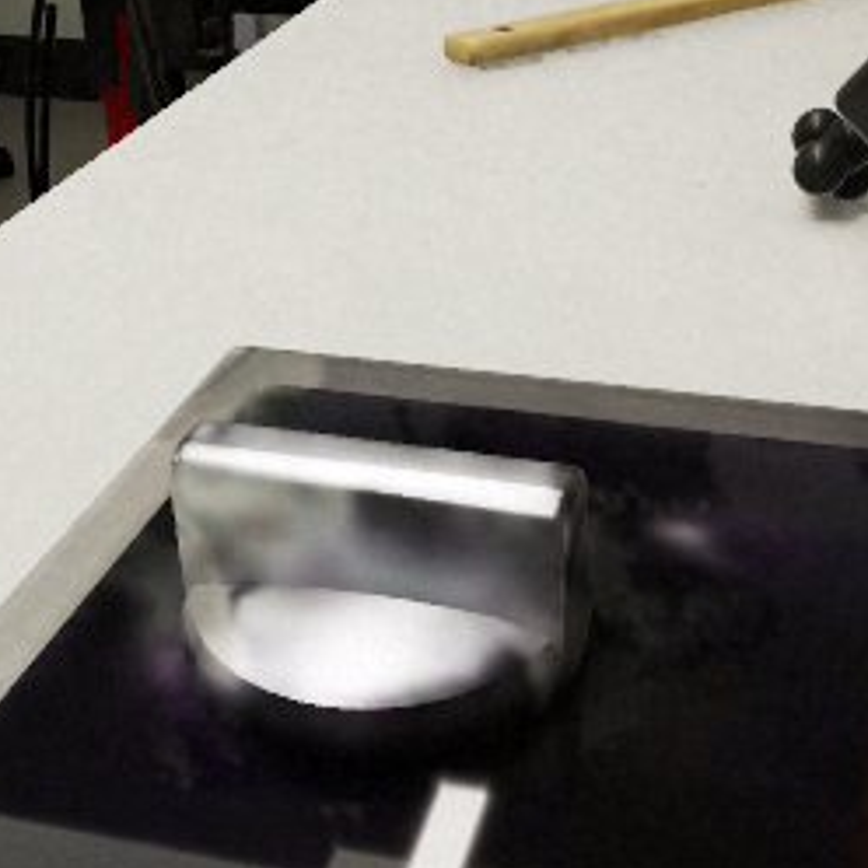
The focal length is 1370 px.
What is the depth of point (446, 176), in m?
0.282
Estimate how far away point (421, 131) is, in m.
0.306
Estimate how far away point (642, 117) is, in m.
0.312
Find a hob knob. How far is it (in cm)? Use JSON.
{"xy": [316, 652], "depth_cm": 13.4}
